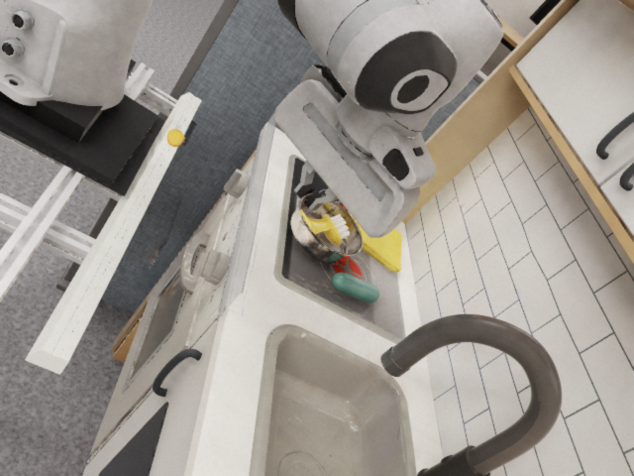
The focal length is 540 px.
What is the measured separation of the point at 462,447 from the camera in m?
0.566

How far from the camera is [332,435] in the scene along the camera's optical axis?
59.5 cm

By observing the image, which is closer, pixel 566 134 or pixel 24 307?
pixel 566 134

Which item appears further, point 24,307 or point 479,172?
point 24,307

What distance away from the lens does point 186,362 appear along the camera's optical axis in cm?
59.5

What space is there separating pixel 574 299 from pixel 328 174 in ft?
0.960

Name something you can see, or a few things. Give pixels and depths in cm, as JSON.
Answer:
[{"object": "oven door", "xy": [156, 329], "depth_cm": 83.2}, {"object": "yellow brush", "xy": [324, 224], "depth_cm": 64.9}, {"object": "oven knob", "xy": [236, 181], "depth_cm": 78.7}]

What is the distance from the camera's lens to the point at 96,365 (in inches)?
43.86

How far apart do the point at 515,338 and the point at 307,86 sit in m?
0.355

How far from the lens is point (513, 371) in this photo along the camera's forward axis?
55.7 centimetres

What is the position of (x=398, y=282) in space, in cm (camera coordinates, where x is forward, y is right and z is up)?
(76.8, 11.7, -6.3)

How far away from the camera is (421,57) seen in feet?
1.456

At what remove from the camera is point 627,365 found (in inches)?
18.00

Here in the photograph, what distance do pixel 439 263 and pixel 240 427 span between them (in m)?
0.412

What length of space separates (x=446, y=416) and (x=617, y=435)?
202 mm

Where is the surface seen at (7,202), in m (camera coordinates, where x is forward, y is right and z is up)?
(0.478, -0.275, 0.031)

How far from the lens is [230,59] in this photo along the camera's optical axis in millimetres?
862
